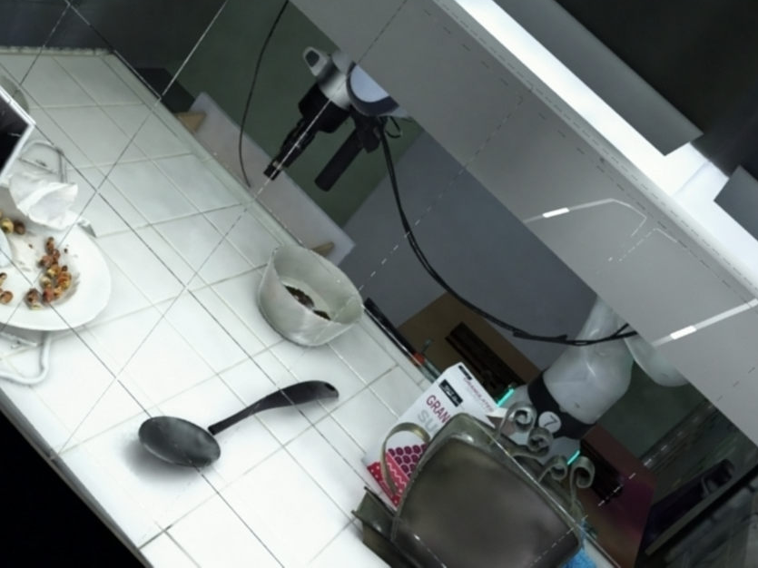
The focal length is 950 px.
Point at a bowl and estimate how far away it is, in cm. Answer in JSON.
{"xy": [290, 299], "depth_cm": 117.9}
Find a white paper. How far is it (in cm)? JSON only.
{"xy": [32, 200], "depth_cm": 96.8}
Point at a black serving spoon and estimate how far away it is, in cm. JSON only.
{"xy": [184, 437], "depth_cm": 96.8}
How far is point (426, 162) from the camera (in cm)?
272.3
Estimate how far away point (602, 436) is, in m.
1.98
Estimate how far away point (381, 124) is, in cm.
151.3
